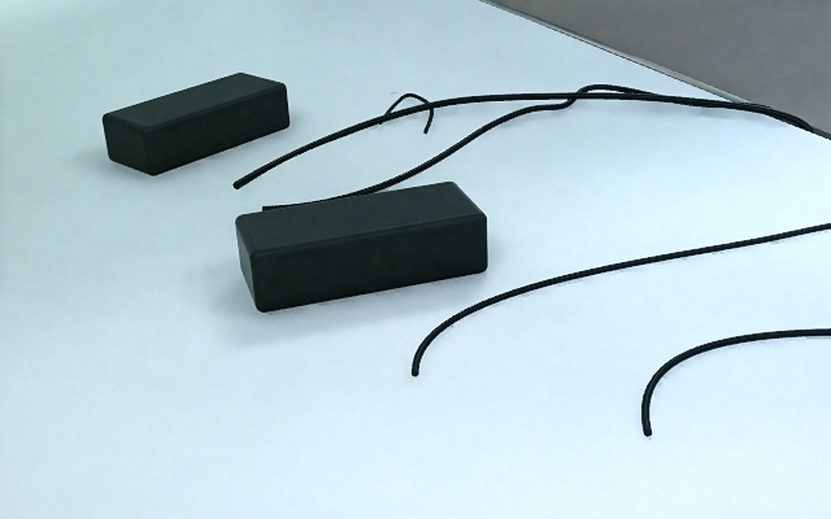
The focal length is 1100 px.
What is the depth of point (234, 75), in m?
0.718
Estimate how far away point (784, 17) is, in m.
0.910
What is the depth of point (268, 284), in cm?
47.9
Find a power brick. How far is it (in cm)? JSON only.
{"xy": [198, 122], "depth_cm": 65.5}
